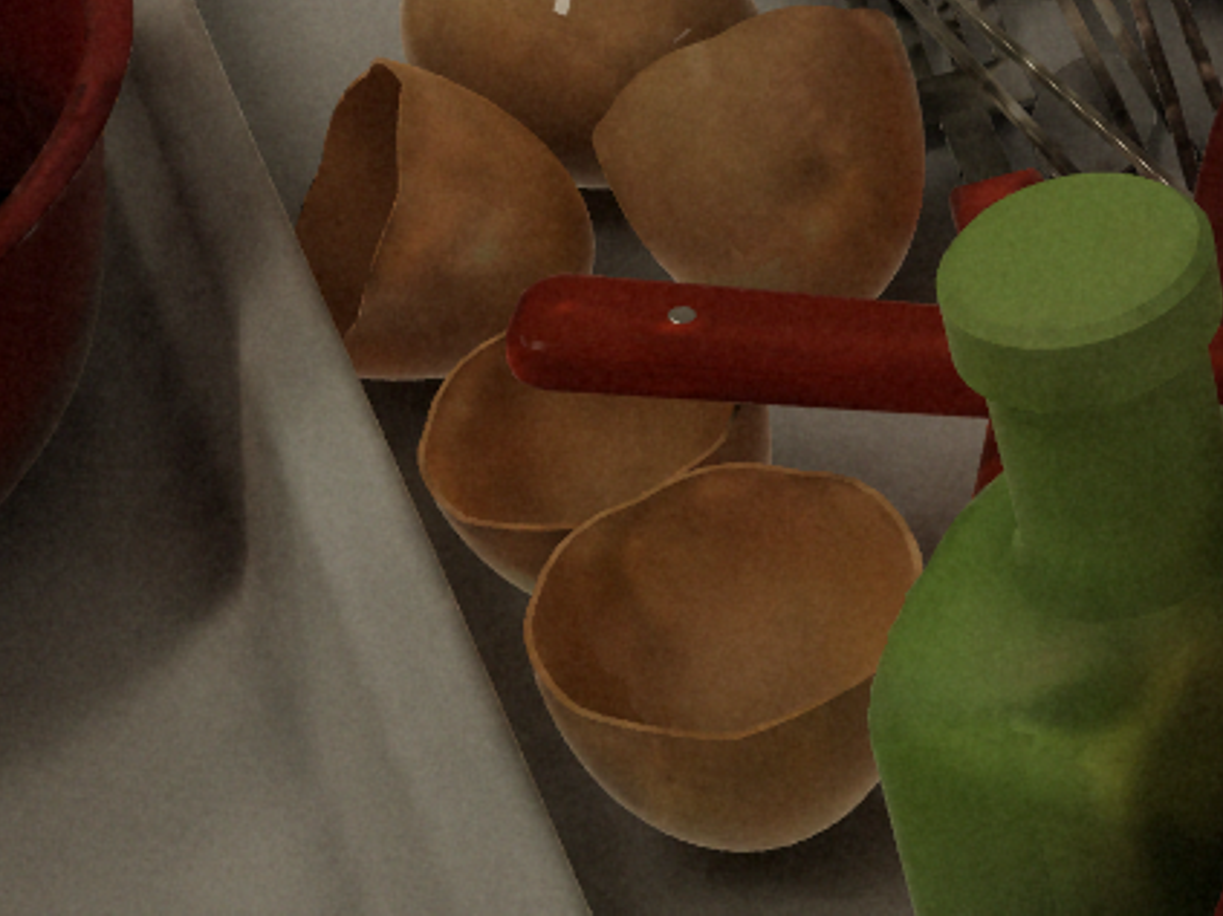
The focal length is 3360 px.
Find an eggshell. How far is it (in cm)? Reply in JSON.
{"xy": [706, 134], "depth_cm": 43.6}
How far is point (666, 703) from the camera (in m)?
0.390
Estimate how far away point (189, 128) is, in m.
0.478
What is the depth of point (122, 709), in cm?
41.8
